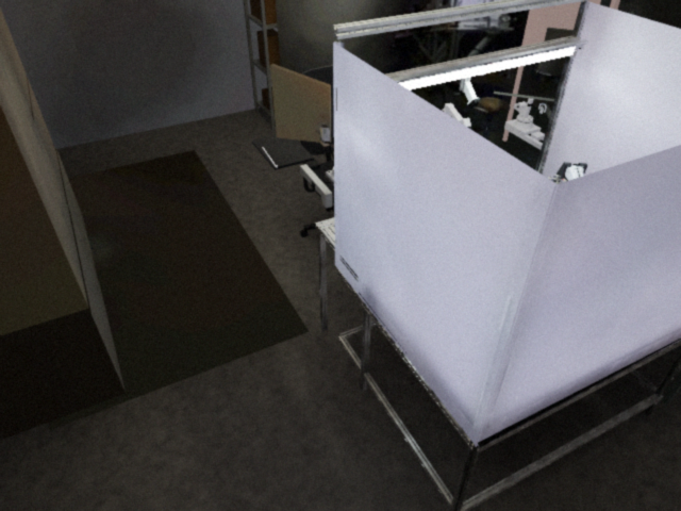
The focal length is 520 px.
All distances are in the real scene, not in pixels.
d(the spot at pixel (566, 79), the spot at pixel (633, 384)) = 1.6 m
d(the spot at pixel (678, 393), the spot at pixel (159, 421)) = 2.7 m
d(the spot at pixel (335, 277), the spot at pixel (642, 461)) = 1.9 m
